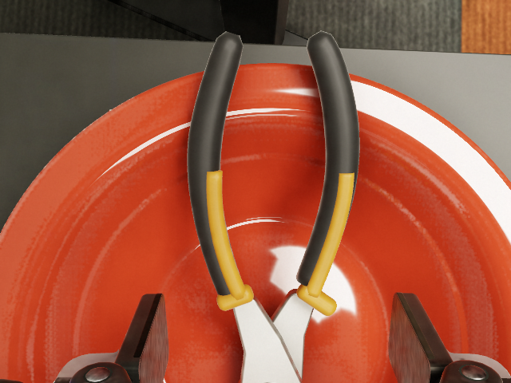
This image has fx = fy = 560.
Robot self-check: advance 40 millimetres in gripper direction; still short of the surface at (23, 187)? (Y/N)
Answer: Y.
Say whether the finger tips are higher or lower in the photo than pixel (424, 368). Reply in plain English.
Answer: In the photo, the finger tips appear higher than pixel (424, 368).
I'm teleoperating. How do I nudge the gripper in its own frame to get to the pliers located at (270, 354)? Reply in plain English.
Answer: The TCP reaches the pliers located at (270, 354) after a tool-frame translation of 2 millimetres left, 22 millimetres down and 12 millimetres forward.
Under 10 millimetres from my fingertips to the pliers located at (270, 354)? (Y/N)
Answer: N.
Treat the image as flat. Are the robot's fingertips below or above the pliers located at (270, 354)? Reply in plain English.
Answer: In the image, the robot's fingertips are above the pliers located at (270, 354).
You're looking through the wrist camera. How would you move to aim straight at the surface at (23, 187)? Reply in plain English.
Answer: Move 97 millimetres left and 21 millimetres up to align with the surface at (23, 187).
